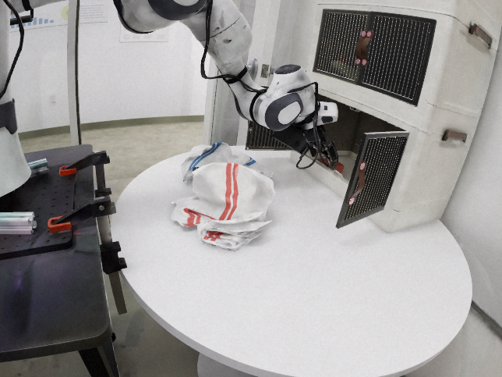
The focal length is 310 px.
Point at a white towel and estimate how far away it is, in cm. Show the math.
Location: (231, 205)
Endpoints: (201, 241), (250, 168)
Apparent span = √((250 - 201)² + (241 - 168)²) = 88 px
Actual span ≈ 16.9 cm
Depth = focal length × actual span / apparent span = 310 × 16.9 / 88 = 59.5 cm
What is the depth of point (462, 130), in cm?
64.1
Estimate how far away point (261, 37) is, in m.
1.09
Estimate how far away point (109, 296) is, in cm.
135.1
